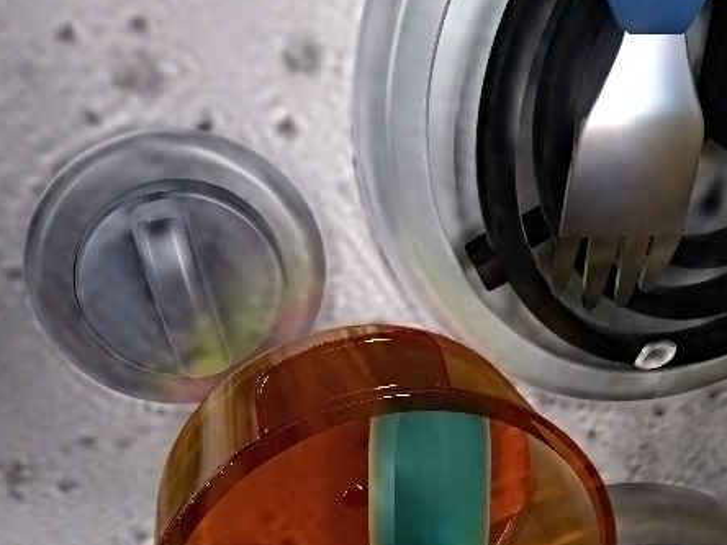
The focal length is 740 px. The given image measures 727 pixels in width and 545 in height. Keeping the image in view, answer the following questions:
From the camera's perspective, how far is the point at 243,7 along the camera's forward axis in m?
0.132

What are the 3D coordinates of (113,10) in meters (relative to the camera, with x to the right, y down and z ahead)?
(-0.040, -0.042, 0.128)

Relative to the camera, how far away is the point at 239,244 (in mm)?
134

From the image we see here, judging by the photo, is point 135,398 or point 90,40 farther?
point 135,398

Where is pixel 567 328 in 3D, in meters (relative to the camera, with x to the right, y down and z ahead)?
(0.041, 0.011, 0.145)

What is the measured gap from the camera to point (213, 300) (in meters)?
0.133

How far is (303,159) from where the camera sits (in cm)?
14.3

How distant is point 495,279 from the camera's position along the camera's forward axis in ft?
0.460

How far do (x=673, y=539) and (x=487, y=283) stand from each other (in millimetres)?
98

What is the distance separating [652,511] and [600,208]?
9.5cm

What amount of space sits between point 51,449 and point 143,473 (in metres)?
0.019

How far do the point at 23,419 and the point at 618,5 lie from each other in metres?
0.132

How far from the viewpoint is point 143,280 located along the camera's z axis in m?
0.133

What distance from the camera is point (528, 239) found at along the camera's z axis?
144 millimetres

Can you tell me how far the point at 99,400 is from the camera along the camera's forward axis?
0.151 m
